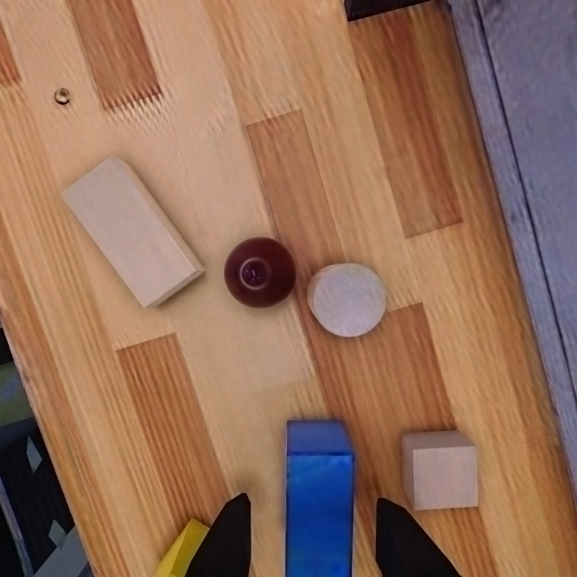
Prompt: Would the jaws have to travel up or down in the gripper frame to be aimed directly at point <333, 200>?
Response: In gripper coordinates, pointing straight at point <333, 200> requires the gripper to move up.

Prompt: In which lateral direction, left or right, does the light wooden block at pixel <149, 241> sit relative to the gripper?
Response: Relative to my fingers, the light wooden block at pixel <149, 241> is on my left.

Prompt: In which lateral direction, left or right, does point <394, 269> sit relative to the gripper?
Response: Relative to my fingers, point <394, 269> is on my right.

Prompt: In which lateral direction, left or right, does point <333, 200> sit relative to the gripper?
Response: Relative to my fingers, point <333, 200> is on my right.

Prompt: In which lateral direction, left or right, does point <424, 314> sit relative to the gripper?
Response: Relative to my fingers, point <424, 314> is on my right.

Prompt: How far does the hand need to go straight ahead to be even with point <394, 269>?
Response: Projected onto the approach axis, the distance from the fingertips to point <394, 269> comes to 2.5 cm.

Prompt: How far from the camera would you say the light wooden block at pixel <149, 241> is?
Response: From the lens, the light wooden block at pixel <149, 241> is about 13.1 cm away.

